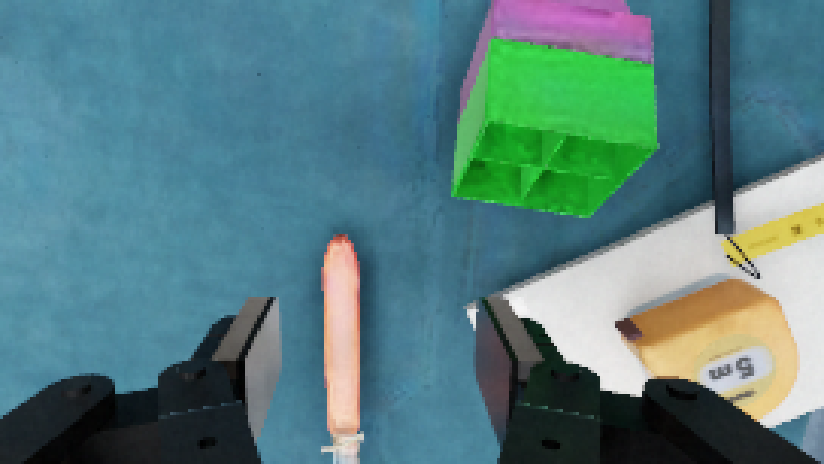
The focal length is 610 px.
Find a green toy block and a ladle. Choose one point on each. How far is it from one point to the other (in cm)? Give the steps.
Green toy block: pixel (507, 156), depth ≈ 23.8 cm
Ladle: pixel (349, 371), depth ≈ 29.8 cm
Difference in the image plane ≈ 11.7 cm
Depth difference = 29.8 − 23.8 = 6.0 cm
Straight-line distance = √(difference in the image plane² + depth difference²) = √(11.7² + 6.0²) = 13.1 cm
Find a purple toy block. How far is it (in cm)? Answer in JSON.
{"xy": [616, 37], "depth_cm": 22.6}
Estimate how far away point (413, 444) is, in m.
0.333
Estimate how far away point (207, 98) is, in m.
0.292
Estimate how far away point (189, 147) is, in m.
0.297
